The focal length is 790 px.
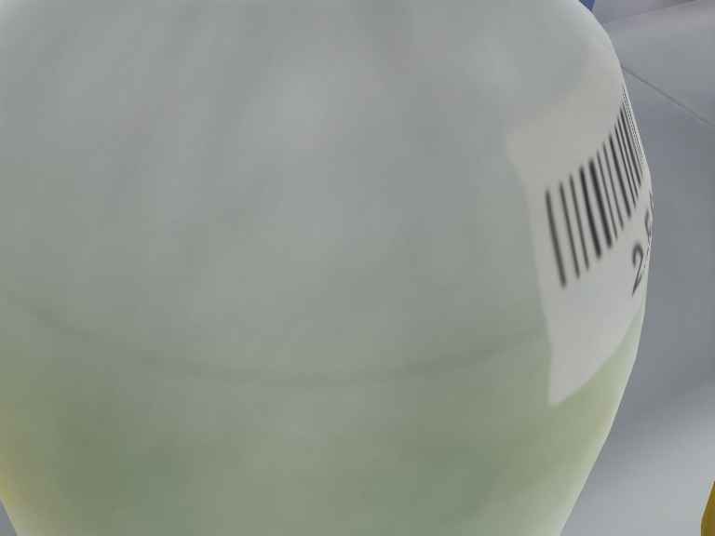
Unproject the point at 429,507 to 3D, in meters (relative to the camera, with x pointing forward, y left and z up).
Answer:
(0.049, -0.004, -0.015)

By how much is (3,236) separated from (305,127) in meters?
0.019

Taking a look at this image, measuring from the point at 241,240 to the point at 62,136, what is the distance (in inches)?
0.47

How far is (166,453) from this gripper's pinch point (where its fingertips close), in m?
0.054

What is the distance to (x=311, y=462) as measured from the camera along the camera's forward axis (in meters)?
0.045

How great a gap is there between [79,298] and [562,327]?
28 mm

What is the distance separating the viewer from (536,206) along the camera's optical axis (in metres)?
0.045

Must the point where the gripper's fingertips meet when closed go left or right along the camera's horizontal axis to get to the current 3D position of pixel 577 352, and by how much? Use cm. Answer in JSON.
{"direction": "right", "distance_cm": 1.8}

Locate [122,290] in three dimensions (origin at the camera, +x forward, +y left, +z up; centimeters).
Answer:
(4.2, 1.3, -0.1)

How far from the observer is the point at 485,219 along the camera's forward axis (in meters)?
0.043

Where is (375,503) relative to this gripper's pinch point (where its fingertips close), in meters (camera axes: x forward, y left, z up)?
(-0.049, -0.005, 0.013)

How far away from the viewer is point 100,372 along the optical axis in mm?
44

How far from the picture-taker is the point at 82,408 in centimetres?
4.6

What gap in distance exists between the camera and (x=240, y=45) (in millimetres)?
42

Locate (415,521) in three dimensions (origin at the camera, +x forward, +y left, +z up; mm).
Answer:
(49, -4, -16)

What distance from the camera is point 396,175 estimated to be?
0.042 metres

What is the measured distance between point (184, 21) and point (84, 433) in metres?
0.024

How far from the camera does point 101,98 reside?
43 mm

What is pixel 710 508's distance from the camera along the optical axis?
0.097 m
